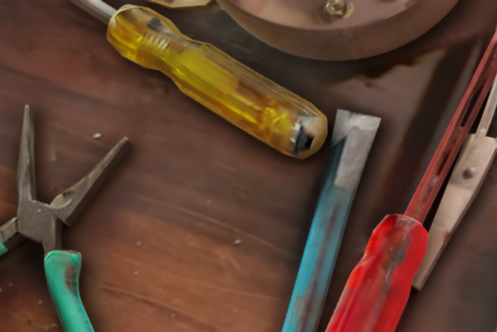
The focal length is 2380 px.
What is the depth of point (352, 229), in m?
1.09
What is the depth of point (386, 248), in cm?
105.5
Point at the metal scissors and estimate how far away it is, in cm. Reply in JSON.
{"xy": [443, 223], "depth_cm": 107.6}
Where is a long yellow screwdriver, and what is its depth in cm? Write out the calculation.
Pixel: (272, 117)
Opposite edges: (183, 92), (211, 45)
Span in the image = sqrt((211 - 183)**2 + (92 - 45)**2) = 55 px
Real span ~ 2.6 cm
Distance = focal length * real span / span in the image = 2380 * 2.6 / 55 = 112.5 cm
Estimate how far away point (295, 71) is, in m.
1.11
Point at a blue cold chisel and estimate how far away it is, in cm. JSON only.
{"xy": [329, 218], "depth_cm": 107.6}
